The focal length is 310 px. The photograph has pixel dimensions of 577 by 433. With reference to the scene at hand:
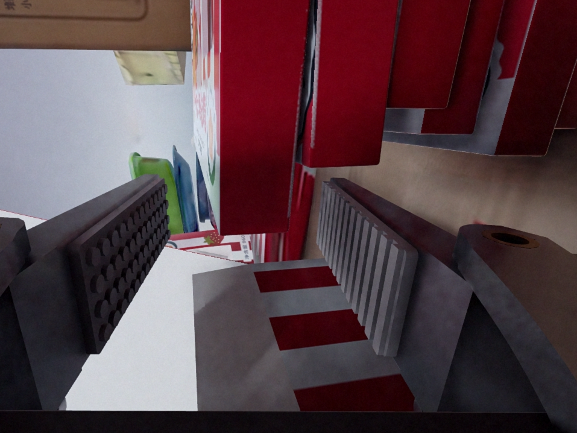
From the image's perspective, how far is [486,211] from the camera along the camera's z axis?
7.25 inches

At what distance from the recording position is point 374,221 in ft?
0.21

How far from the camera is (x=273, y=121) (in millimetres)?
89

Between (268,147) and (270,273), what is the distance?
65mm

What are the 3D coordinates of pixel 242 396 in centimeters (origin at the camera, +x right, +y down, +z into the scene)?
(-1.3, 5.0, 8.4)

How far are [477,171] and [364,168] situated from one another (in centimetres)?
11.5

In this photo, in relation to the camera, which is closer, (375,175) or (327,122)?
(327,122)

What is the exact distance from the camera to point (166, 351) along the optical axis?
0.18 meters

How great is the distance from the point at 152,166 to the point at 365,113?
776 millimetres

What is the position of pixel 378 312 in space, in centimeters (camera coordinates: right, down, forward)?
(1.7, 1.8, 6.1)

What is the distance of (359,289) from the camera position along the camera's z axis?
0.07 meters

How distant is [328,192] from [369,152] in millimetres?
19

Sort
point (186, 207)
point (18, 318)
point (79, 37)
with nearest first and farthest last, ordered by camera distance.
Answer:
1. point (18, 318)
2. point (79, 37)
3. point (186, 207)

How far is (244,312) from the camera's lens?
11.3cm

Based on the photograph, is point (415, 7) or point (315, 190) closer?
point (415, 7)

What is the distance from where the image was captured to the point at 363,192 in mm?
85

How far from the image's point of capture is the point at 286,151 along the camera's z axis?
0.09 meters

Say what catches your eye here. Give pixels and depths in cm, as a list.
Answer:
- snack box (257, 174): 9.3 cm
- blue basin (184, 188): 76.2 cm
